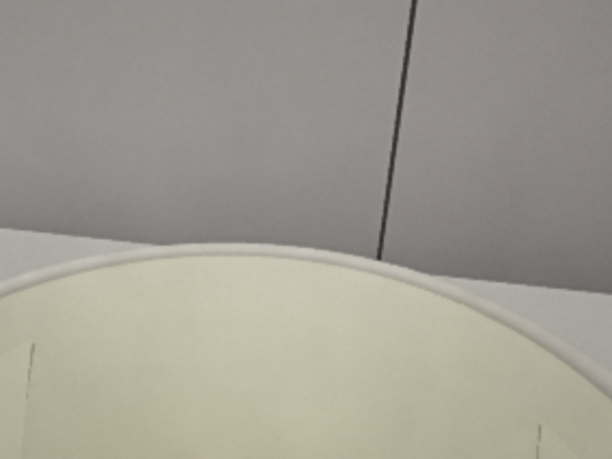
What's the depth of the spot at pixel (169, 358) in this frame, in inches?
about 2.8 in
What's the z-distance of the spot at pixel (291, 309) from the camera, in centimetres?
about 7.1 cm
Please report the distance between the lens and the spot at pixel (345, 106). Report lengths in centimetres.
about 38.5 cm
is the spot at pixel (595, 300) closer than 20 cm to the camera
no
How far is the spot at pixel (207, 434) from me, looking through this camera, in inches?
about 3.0 in
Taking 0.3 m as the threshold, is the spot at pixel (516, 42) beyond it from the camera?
yes
